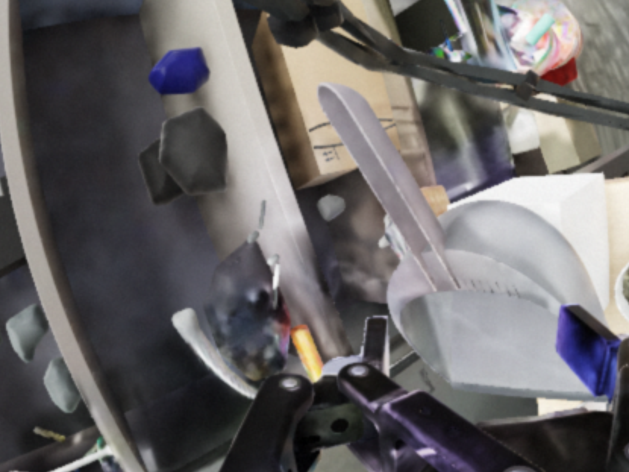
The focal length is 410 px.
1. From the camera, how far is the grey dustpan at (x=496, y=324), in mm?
Along the camera's viewing axis, the grey dustpan at (x=496, y=324) is 365 mm out.
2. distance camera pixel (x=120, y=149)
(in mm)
The distance from the camera to pixel (x=120, y=149) comes out to 907 mm.
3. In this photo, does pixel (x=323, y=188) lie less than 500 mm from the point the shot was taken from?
no
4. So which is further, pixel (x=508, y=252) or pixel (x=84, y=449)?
In terms of distance to the camera, between pixel (x=508, y=252) and pixel (x=84, y=449) the larger belongs to pixel (x=84, y=449).
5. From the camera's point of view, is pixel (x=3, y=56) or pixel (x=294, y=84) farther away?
Of pixel (x=294, y=84) and pixel (x=3, y=56), the one sitting further away is pixel (x=294, y=84).
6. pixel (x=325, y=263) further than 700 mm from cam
yes
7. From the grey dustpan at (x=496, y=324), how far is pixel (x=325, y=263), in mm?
The real-world distance between the grey dustpan at (x=496, y=324) and pixel (x=325, y=263) is approximately 864 mm.
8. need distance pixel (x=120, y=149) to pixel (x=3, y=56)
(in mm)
Measured point to point, pixel (x=120, y=149) and pixel (x=3, y=56) are 486 mm apart.
